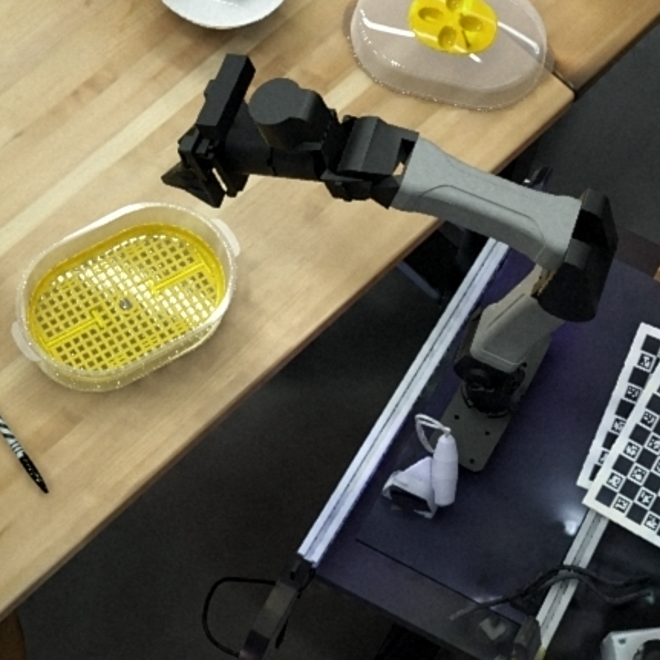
camera to the yellow strainer insert at (210, 271) distance pls
Give it in centimetres. 285 cm
i need the depth for point (112, 496)
Give it in centimetres. 275 cm
Which is closer to where the photo was taken from, point (152, 112) or point (340, 127)? point (340, 127)
